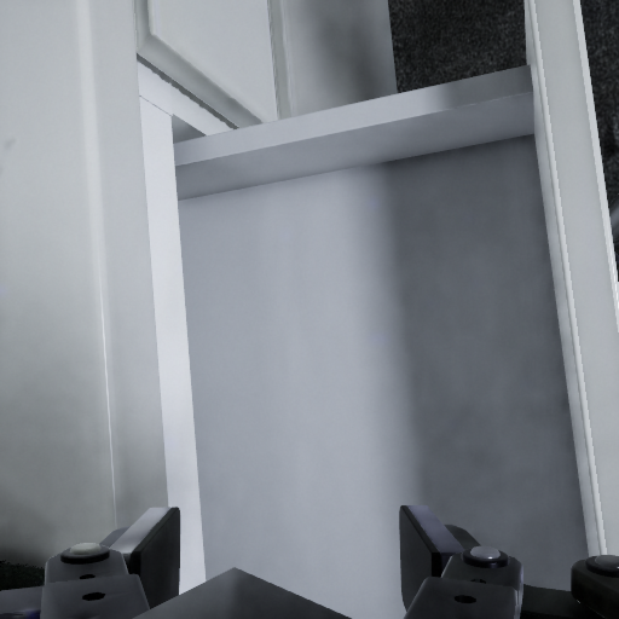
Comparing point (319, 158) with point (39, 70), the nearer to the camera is point (39, 70).
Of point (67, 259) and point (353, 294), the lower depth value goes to point (67, 259).
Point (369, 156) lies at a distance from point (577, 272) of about 17.5 centimeters.
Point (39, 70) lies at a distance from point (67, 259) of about 7.6 centimeters.
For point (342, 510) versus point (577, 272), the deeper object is point (342, 510).
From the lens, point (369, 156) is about 39.6 centimeters away.
